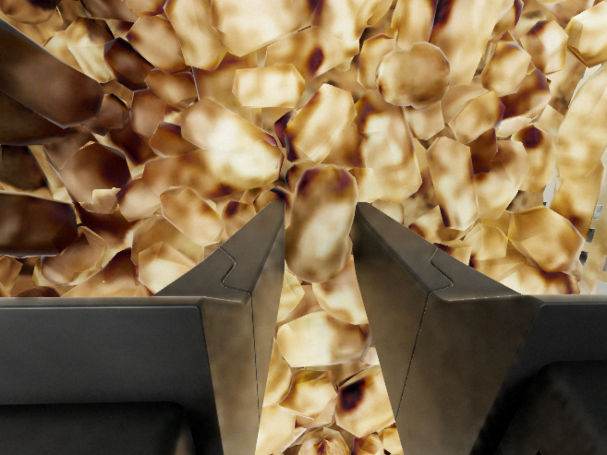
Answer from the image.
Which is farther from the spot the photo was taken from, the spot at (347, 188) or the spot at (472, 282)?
the spot at (347, 188)
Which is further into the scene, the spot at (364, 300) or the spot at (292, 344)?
the spot at (292, 344)
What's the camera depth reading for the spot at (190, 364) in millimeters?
42 mm
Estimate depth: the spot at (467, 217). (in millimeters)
144 mm
